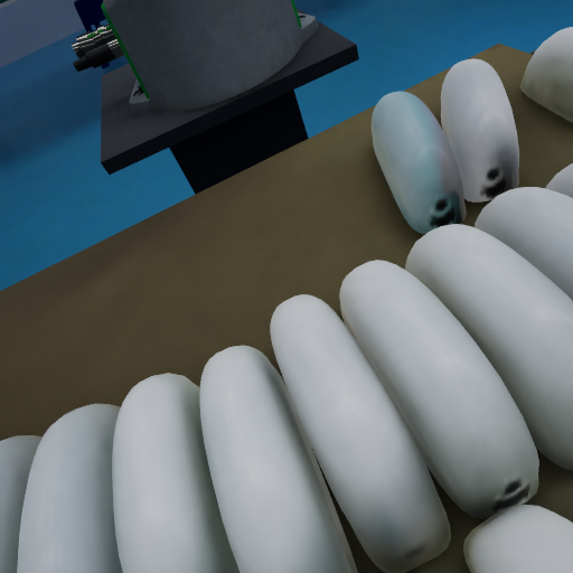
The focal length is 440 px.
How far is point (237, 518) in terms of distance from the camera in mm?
111

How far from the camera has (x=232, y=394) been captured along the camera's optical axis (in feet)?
0.43

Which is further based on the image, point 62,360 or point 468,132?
point 62,360

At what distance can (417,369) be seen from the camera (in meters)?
0.12

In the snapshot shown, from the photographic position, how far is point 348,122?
29.2cm

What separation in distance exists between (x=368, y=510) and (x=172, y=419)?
6.5 centimetres

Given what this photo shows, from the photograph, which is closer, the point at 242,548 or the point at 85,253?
the point at 242,548

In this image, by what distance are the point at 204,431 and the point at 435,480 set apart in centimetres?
7.3

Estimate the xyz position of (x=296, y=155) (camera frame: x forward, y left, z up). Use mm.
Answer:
(285, -6, 86)

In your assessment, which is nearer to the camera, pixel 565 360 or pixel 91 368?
pixel 565 360

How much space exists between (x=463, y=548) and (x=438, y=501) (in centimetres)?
1.6

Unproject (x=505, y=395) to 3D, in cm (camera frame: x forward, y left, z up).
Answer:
(11.6, -5.8, -2.9)

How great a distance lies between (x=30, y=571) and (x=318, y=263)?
0.15m

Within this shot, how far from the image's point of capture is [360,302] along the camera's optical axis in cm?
14.7

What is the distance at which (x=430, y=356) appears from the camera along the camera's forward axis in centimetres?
12.1

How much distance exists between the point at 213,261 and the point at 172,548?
0.15 metres

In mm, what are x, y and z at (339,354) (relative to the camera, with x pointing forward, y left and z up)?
(131, -16, -20)

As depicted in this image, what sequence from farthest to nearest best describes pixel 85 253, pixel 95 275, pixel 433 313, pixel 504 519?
1. pixel 85 253
2. pixel 95 275
3. pixel 433 313
4. pixel 504 519

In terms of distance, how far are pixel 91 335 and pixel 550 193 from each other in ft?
0.71

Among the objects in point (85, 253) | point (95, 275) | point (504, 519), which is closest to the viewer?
point (504, 519)

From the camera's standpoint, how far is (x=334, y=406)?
0.12 m

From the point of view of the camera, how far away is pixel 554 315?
0.12 meters

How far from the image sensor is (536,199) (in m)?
0.15
